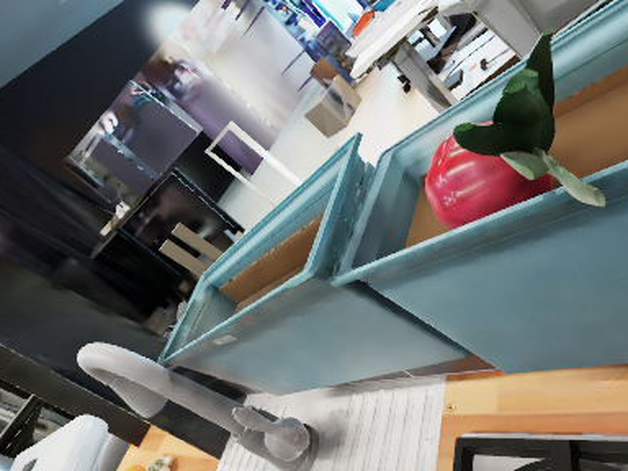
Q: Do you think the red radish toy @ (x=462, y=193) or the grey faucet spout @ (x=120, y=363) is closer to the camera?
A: the red radish toy
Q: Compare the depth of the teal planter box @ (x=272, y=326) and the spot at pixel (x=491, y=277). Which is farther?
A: the teal planter box @ (x=272, y=326)
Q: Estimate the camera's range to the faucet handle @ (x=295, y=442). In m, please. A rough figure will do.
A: 0.32 meters
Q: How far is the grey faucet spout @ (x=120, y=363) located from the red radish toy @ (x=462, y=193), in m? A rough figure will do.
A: 0.30 meters
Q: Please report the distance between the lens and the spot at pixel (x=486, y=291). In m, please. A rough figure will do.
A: 0.16 meters
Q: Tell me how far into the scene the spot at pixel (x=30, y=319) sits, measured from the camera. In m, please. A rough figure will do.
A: 0.44 meters
